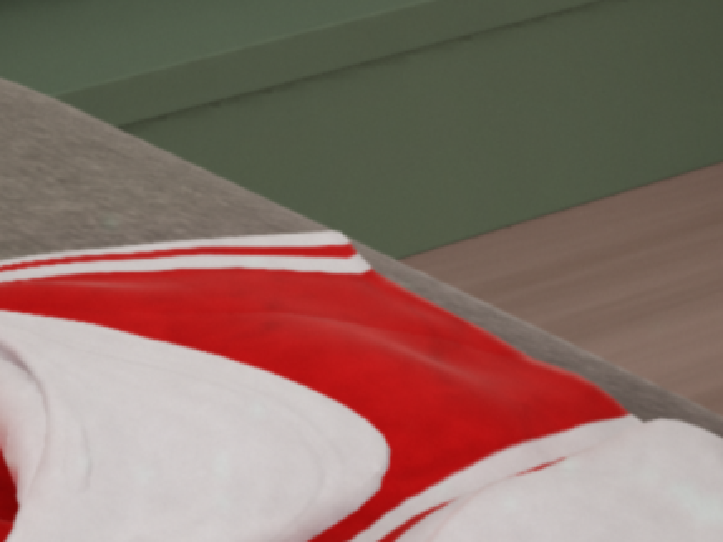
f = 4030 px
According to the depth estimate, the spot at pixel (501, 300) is 171 centimetres from the camera.
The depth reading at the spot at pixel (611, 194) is 182 centimetres.
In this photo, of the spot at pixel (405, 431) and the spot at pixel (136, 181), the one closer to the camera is the spot at pixel (405, 431).
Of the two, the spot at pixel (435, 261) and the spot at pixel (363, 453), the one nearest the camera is the spot at pixel (363, 453).
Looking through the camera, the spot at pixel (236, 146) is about 166 centimetres away.
